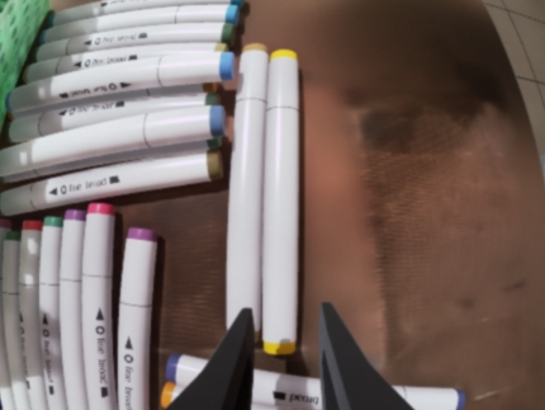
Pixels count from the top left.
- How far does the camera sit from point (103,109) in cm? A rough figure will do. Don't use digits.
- Sixteen centimetres.
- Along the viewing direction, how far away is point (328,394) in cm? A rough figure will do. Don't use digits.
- Eight centimetres.
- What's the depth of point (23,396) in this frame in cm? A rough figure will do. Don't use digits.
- Thirteen centimetres.
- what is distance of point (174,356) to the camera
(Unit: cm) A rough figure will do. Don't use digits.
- Fourteen centimetres.
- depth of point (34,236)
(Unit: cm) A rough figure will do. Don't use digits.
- Fifteen centimetres.
